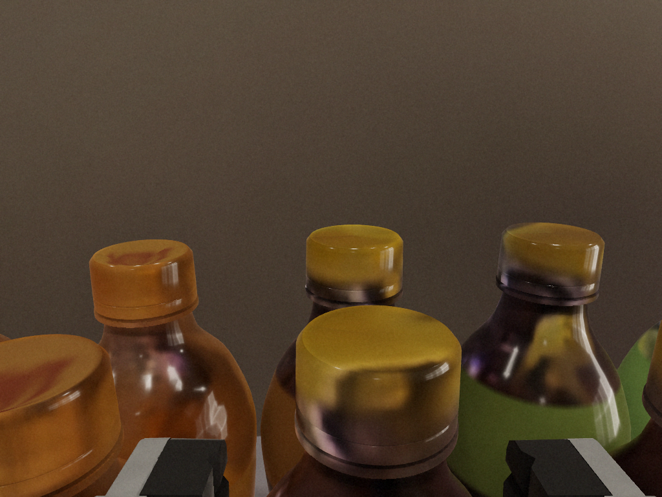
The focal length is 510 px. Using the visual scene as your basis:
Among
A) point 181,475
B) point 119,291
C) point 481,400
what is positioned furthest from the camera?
point 481,400

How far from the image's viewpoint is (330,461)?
8.8 cm

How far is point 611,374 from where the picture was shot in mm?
164

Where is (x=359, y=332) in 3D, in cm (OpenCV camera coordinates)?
(0.5, 1.6, 9.7)

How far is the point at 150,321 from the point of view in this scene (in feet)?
0.49

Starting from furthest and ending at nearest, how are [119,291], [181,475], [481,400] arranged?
[481,400] → [119,291] → [181,475]

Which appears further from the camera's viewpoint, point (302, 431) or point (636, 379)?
point (636, 379)

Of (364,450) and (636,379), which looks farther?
(636,379)

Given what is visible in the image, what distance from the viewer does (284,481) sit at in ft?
0.37

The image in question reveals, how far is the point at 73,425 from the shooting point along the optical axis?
0.278ft

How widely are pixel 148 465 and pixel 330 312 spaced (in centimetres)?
4.3

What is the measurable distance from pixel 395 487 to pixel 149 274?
0.09m

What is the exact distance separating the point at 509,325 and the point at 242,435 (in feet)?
0.31

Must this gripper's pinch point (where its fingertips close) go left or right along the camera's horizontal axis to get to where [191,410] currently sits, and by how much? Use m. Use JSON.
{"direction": "left", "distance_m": 0.048}

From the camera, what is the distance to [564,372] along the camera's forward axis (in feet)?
0.52

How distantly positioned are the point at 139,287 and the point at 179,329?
0.066 feet

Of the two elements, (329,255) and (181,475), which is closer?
(181,475)

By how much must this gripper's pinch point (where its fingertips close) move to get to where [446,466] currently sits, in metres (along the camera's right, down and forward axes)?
(0.016, 0.002, 0.004)

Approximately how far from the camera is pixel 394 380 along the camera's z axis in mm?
82

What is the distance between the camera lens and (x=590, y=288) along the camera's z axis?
0.515 feet

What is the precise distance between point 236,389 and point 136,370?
0.109ft

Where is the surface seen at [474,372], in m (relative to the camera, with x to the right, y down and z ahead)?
(0.048, 0.041, 0.171)

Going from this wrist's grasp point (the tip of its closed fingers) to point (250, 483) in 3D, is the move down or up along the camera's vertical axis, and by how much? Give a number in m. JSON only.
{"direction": "down", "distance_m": 0.039}

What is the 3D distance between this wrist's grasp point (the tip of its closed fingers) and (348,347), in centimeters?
2.4

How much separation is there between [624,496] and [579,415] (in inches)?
3.40

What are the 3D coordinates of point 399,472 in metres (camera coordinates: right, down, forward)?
(0.012, 0.038, 0.086)

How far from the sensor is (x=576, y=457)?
8.5cm
